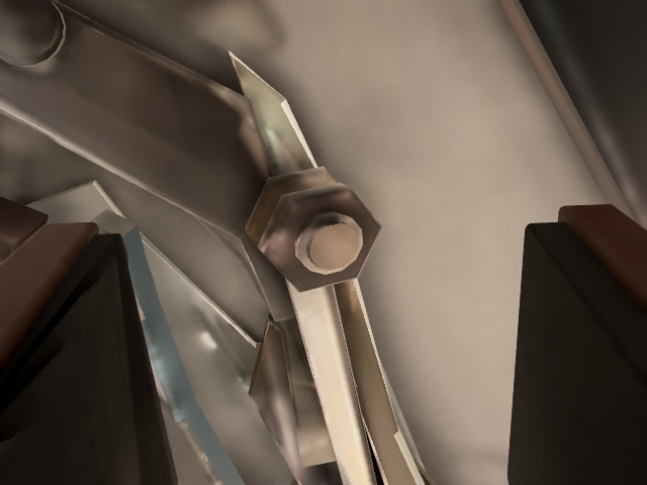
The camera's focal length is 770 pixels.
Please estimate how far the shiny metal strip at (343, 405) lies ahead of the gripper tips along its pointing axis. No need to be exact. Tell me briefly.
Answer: Around 5 centimeters forward.
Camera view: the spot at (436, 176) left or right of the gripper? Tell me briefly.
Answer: Right.
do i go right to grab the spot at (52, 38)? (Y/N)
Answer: N
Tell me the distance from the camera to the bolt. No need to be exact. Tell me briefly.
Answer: Maybe 10 centimeters.
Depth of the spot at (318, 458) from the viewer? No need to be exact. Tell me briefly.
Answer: 13 centimeters, roughly.
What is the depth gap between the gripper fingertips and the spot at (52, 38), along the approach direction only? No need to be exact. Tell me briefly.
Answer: About 6 centimeters, forward only.
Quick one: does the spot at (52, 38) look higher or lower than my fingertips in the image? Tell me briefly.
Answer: In the image, the spot at (52, 38) appears higher than the fingertips.
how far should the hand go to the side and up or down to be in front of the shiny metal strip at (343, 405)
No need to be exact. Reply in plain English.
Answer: 0 centimeters to the right and 4 centimeters down in the tool frame.
